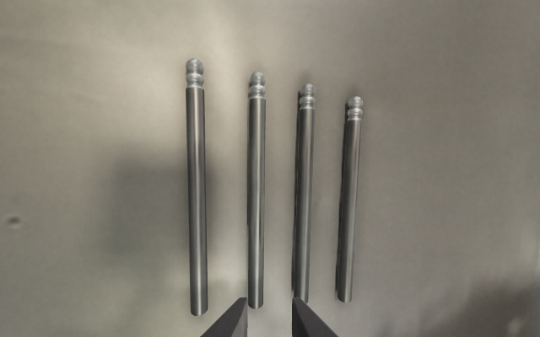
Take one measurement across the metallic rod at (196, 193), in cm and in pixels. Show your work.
True size ≈ 14.1 cm
Endpoints: (194, 58), (198, 315)
Size in the image = √((198 - 194)² + (315 - 58)²) = 257 px
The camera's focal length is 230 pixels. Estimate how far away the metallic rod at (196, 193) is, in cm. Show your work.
Distance from the camera = focal length × true size / size in the image = 230 × 14.1 / 257 = 12.6 cm
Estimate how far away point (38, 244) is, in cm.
11.0
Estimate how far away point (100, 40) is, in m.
0.110
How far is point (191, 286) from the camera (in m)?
0.128
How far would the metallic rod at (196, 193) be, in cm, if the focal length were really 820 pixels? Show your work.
Distance from the camera = focal length × true size / size in the image = 820 × 14.1 / 257 = 45.0 cm
